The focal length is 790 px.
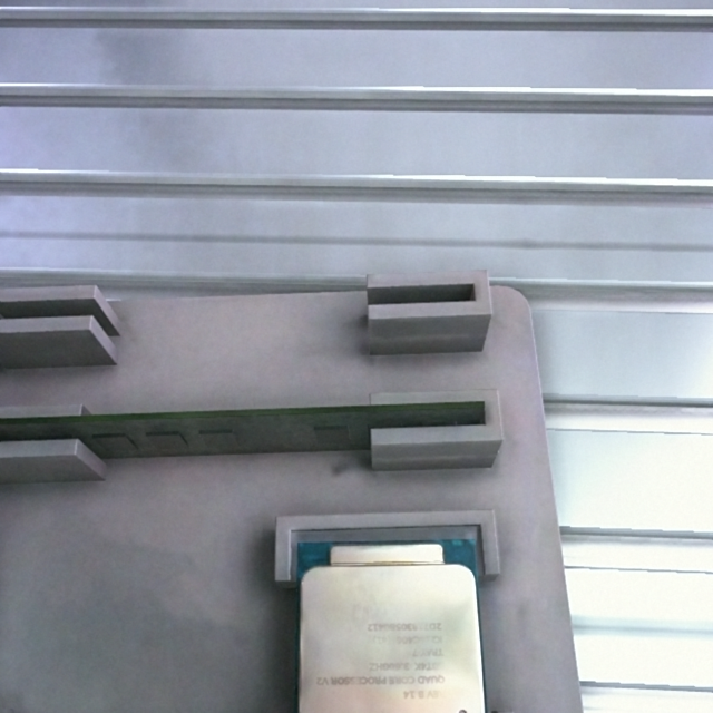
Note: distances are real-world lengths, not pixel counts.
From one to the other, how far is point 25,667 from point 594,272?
0.202 metres

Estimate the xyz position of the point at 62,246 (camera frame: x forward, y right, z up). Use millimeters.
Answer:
(266, -99, 37)

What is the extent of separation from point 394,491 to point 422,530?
0.059 ft

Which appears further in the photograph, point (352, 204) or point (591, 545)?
point (352, 204)

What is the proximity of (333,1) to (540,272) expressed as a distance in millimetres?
142

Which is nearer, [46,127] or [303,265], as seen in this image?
[303,265]

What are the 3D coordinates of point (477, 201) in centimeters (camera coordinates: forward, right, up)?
(27.8, 4.3, 5.5)

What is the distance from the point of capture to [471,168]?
274 mm

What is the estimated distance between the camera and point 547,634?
20.2 cm

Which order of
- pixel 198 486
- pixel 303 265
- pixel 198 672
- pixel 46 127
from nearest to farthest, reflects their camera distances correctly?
pixel 198 672, pixel 198 486, pixel 303 265, pixel 46 127

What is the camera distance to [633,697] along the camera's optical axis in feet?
0.689

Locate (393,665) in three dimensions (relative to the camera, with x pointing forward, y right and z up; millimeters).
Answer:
(185, 9, -73)

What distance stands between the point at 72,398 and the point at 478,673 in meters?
0.138

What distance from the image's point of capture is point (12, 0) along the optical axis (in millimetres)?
316

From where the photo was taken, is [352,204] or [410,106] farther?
[410,106]

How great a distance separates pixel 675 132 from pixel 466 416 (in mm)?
149

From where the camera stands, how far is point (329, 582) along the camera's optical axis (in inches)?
7.63

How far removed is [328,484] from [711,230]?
0.153m

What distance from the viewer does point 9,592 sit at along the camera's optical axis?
0.211 metres

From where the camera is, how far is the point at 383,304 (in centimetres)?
21.6

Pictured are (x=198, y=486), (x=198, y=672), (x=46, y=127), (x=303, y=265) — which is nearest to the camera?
(x=198, y=672)

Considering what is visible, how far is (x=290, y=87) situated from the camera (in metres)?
0.293

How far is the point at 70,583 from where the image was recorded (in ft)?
0.693
